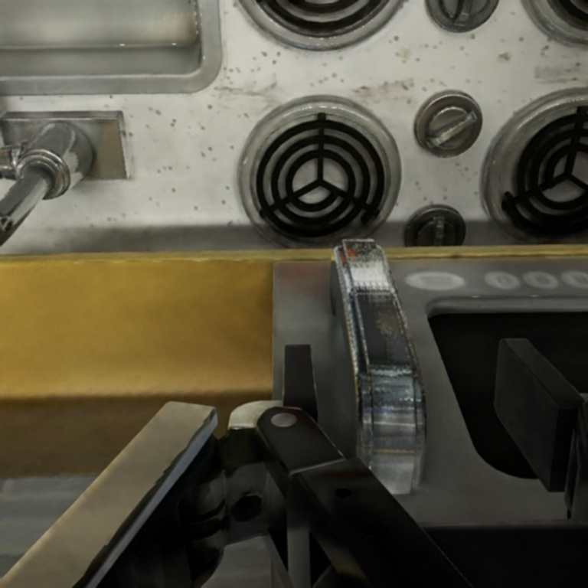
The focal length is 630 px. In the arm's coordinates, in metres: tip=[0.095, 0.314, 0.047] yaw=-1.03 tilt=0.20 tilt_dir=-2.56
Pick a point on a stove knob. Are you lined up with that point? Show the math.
Stove knob: at (444, 128)
Where the gripper would land: (393, 331)
Offset right in the picture ≈ 0.094 m
Offset up in the picture ≈ -0.043 m (measured parallel to the ground, though from here the point appears above the landing spot)
Picture right, in the arm's axes = (cos(yaw), sin(yaw)) = (cos(-1.03), sin(-1.03)) = (0.515, -0.857)
Picture up, in the arm's axes = (-sin(yaw), cos(yaw)) = (0.857, 0.515)
Move = offset right × picture right + offset up × picture up = 0.094 × (0.515, -0.857) + (-0.043) × (0.857, 0.515) = (0.012, -0.103) m
New position = tip + move = (0.095, 0.314) + (0.012, -0.103) = (0.107, 0.211) m
Length of the move = √(0.012² + (-0.103)²) = 0.104 m
Lined up (within 0.02 m)? 0.104 ≥ 0.02, so no
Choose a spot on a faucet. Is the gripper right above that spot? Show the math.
Faucet: at (14, 215)
Where the gripper would land: (393, 331)
Offset right in the picture ≈ -0.192 m
Offset up in the picture ≈ -0.047 m (measured parallel to the ground, though from here the point appears above the landing spot)
Picture right, in the arm's axes = (cos(yaw), sin(yaw)) = (cos(-1.03), sin(-1.03)) = (0.515, -0.857)
Picture up, in the arm's axes = (-sin(yaw), cos(yaw)) = (0.857, 0.515)
Move = offset right × picture right + offset up × picture up = -0.192 × (0.515, -0.857) + (-0.047) × (0.857, 0.515) = (-0.139, 0.140) m
New position = tip + move = (0.095, 0.314) + (-0.139, 0.140) = (-0.044, 0.454) m
Length of the move = √((-0.139)² + 0.140²) = 0.197 m
Lined up (within 0.02 m)? 0.197 ≥ 0.02, so no
